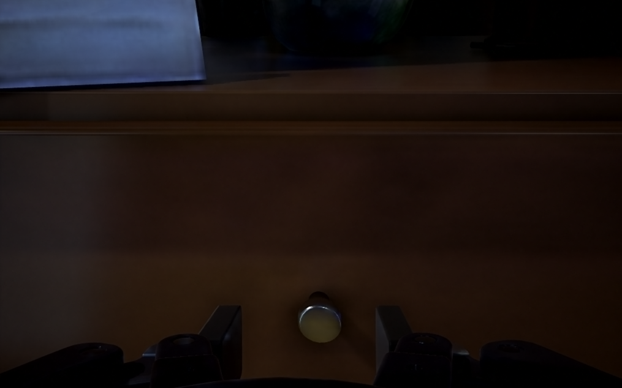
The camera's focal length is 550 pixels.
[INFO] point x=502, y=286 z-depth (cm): 18.7
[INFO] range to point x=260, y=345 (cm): 19.6
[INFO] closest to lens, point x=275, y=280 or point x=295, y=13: point x=275, y=280
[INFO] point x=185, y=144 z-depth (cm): 17.3
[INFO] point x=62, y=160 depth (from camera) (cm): 17.5
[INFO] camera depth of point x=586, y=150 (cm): 17.2
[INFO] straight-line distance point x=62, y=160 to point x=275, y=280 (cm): 7.9
